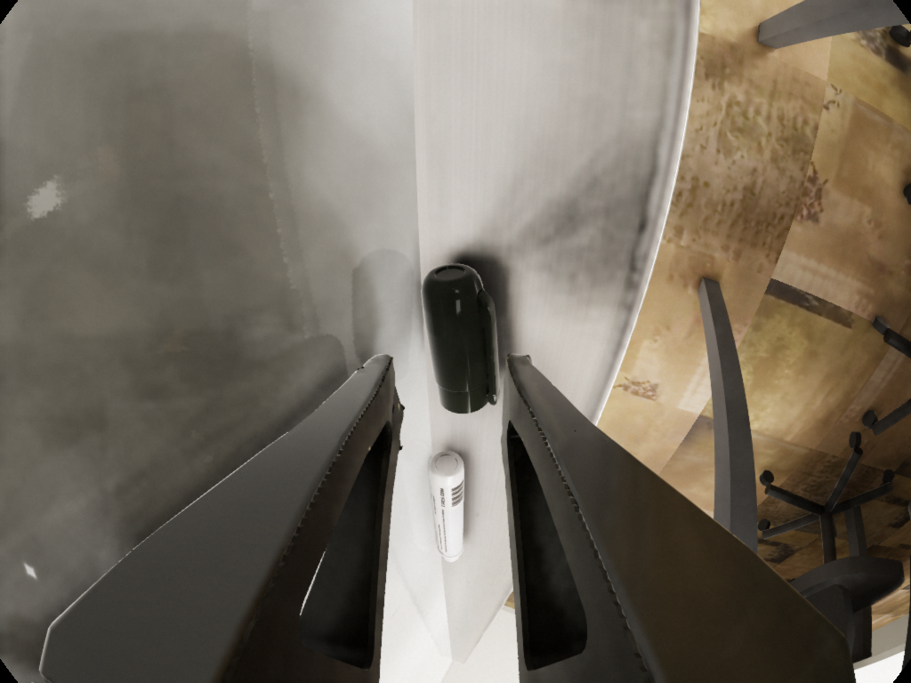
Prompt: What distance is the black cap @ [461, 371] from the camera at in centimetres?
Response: ~9.9 cm

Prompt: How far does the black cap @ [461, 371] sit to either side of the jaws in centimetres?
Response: right by 0.3 cm

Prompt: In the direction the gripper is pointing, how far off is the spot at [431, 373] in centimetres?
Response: ~3.5 cm

